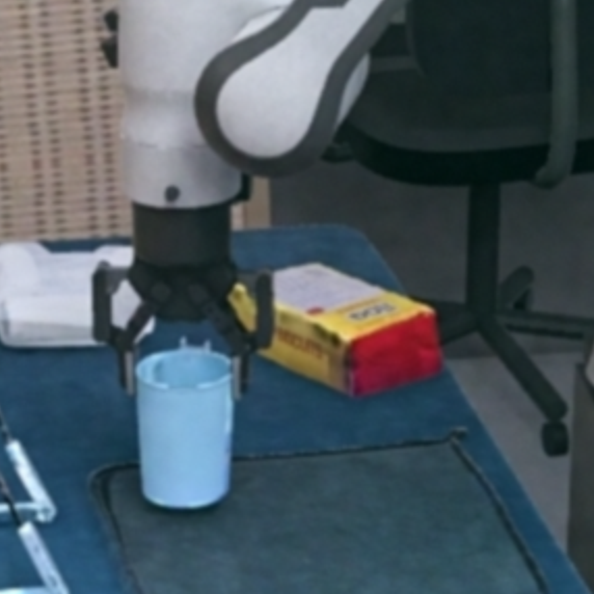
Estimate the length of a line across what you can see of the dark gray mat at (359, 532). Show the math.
True span: about 31.0 cm
Endpoints: (112, 559), (510, 517)
Span in pixels = sqrt((510 - 112)^2 + (559 - 517)^2) = 400 px
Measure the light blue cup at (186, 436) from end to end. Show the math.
True span: about 13.7 cm
Endpoints: (181, 340), (191, 506)
Span in pixels = sqrt((191 - 181)^2 + (506 - 340)^2) = 166 px
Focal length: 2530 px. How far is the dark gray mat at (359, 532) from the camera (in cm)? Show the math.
Distance from the camera = focal length * true span / span in pixels = 2530 * 31.0 / 400 = 196.1 cm
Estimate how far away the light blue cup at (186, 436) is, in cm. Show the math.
Distance from the camera = focal length * true span / span in pixels = 2530 * 13.7 / 166 = 208.8 cm
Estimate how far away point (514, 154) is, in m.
3.796
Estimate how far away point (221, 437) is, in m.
1.929
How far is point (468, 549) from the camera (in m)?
1.890
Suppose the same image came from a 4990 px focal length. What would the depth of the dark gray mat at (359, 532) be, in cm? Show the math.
Distance from the camera = focal length * true span / span in pixels = 4990 * 31.0 / 400 = 386.7 cm
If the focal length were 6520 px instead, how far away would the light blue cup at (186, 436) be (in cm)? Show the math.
Distance from the camera = focal length * true span / span in pixels = 6520 * 13.7 / 166 = 538.1 cm
